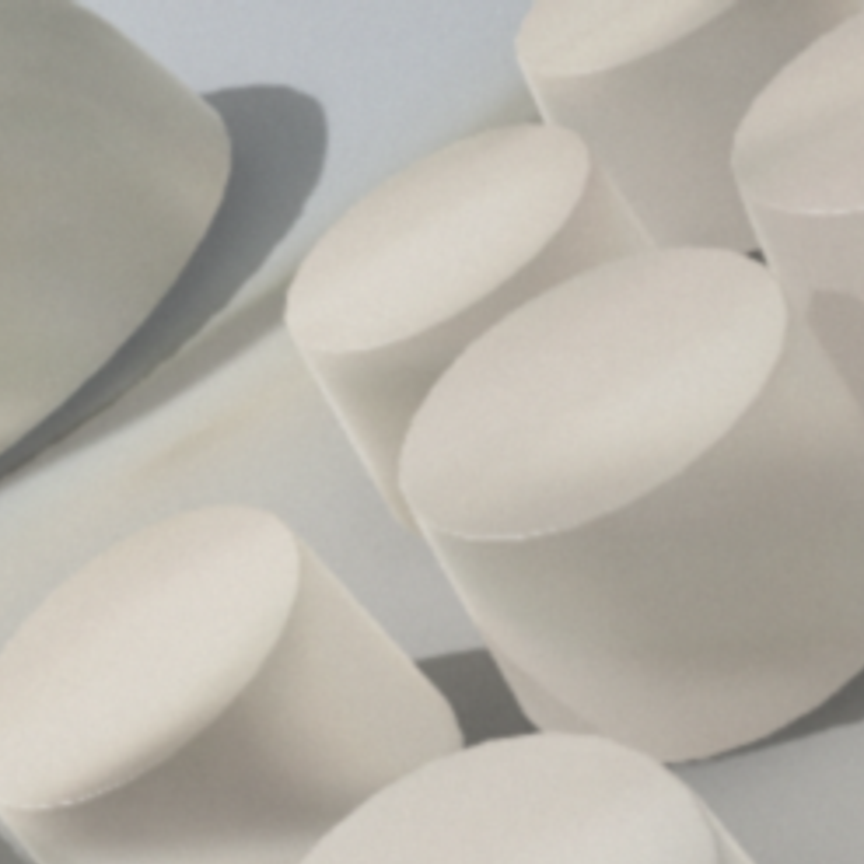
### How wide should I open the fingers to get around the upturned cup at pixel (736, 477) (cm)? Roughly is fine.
5

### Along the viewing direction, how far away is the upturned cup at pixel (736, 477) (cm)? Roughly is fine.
18

